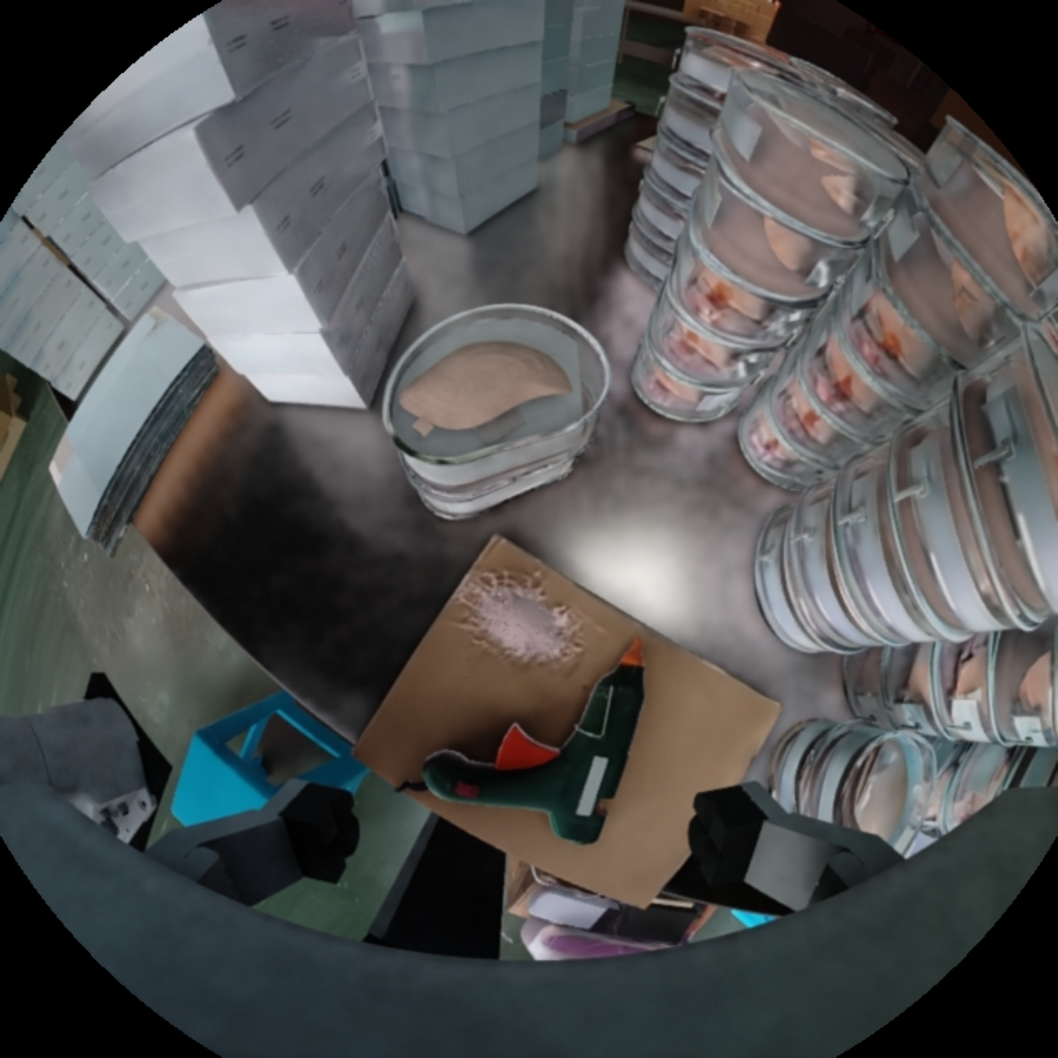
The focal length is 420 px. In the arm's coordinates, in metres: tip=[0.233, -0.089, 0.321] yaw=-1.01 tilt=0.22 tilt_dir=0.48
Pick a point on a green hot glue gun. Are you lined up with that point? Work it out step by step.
Green hot glue gun: at (558, 792)
Spot straight below the gripper: (521, 681)
Offset right in the picture ≈ 0.029 m
Offset up in the picture ≈ -0.090 m
Picture right, in the arm's axes = (cos(yaw), sin(yaw)) = (cos(-1.01), sin(-1.01)) = (0.532, -0.847)
Picture up, in the arm's axes = (-sin(yaw), cos(yaw)) = (0.847, 0.532)
Move = offset right × picture right + offset up × picture up = 0.029 × (0.532, -0.847) + (-0.090) × (0.847, 0.532) = (-0.061, -0.072) m
Target = tip + move = (0.233, -0.089) + (-0.061, -0.072) = (0.172, -0.161) m
Length of the move = √((-0.061)² + (-0.072)²) = 0.094 m
Lined up (within 0.02 m)? 0.094 ≥ 0.02, so no
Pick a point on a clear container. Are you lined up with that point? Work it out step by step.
Clear container: at (532, 382)
Spot straight below the gripper: (521, 681)
Offset right in the picture ≈ 0.007 m
Offset up in the picture ≈ 0.210 m
Picture right, in the arm's axes = (cos(yaw), sin(yaw)) = (cos(-1.01), sin(-1.01)) = (0.532, -0.847)
Picture up, in the arm's axes = (-sin(yaw), cos(yaw)) = (0.847, 0.532)
Move = offset right × picture right + offset up × picture up = 0.007 × (0.532, -0.847) + 0.210 × (0.847, 0.532) = (0.182, 0.106) m
Target = tip + move = (0.233, -0.089) + (0.182, 0.106) = (0.415, 0.017) m
Length of the move = √(0.182² + 0.106²) = 0.211 m
Lined up (within 0.02 m)? 0.211 ≥ 0.02, so no
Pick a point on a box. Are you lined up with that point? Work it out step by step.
Box: at (288, 301)
Spot straight below the gripper: (521, 681)
Offset right in the picture ≈ -0.174 m
Offset up in the picture ≈ 0.265 m
Picture right, in the arm's axes = (cos(yaw), sin(yaw)) = (cos(-1.01), sin(-1.01)) = (0.532, -0.847)
Picture up, in the arm's axes = (-sin(yaw), cos(yaw)) = (0.847, 0.532)
Move = offset right × picture right + offset up × picture up = -0.174 × (0.532, -0.847) + 0.265 × (0.847, 0.532) = (0.132, 0.288) m
Target = tip + move = (0.233, -0.089) + (0.132, 0.288) = (0.365, 0.199) m
Length of the move = √(0.132² + 0.288²) = 0.317 m
Lined up (within 0.02 m)? 0.317 ≥ 0.02, so no
